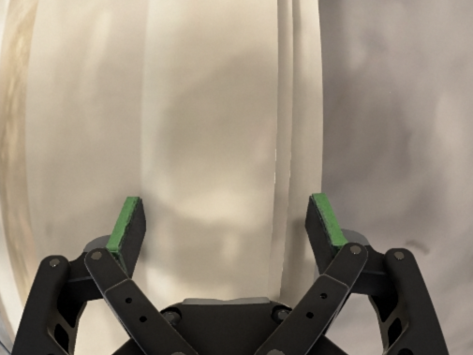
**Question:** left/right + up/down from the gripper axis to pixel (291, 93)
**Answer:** 1.5in to the right; 2.1in up.

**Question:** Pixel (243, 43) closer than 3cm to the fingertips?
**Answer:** No.

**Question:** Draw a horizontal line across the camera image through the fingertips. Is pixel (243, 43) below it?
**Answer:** No.

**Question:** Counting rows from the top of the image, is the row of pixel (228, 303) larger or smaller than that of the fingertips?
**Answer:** Larger.

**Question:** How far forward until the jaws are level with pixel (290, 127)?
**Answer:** 0.5in.

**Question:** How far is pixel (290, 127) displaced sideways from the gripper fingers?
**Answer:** 1.4in to the right.

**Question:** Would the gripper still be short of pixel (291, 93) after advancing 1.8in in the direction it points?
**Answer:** No.

